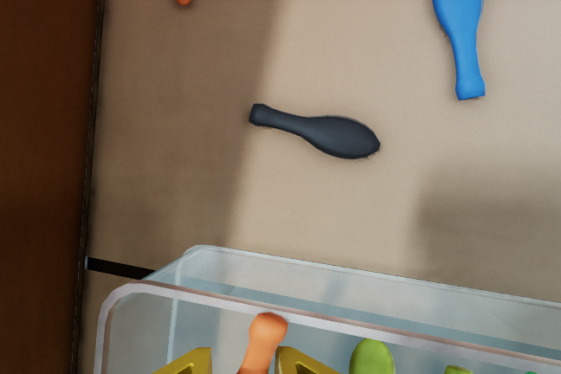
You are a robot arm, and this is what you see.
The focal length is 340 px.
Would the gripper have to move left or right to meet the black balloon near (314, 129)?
right
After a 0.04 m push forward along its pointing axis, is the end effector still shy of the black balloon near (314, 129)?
yep
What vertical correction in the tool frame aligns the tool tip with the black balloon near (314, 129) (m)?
up 0.048 m
